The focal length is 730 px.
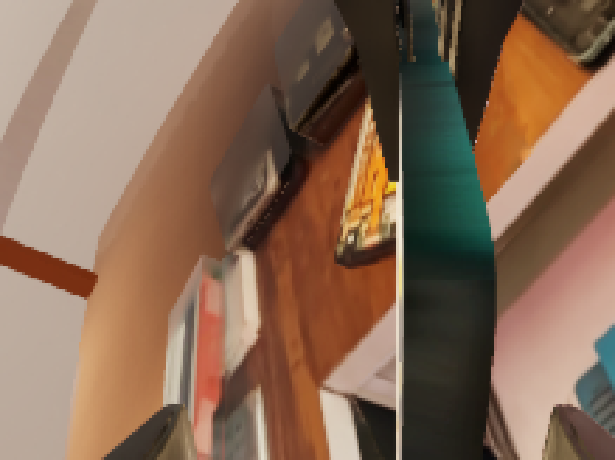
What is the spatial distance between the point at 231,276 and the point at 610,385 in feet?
0.974

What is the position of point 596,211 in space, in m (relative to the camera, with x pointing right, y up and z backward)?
(0.164, 0.011, -0.390)

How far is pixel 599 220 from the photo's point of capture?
385 millimetres

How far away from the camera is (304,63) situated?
0.520 m

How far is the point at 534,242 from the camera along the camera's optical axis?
427 millimetres

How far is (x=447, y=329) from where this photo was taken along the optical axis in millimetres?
69

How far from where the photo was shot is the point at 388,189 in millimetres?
376

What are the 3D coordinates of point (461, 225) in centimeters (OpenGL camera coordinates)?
(1.6, 0.0, -7.3)

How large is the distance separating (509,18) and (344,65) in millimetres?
347

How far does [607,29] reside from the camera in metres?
0.271

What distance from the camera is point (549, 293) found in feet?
1.311

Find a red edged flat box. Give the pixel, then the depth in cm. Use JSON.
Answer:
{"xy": [200, 368], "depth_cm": 47.4}

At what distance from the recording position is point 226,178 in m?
0.605
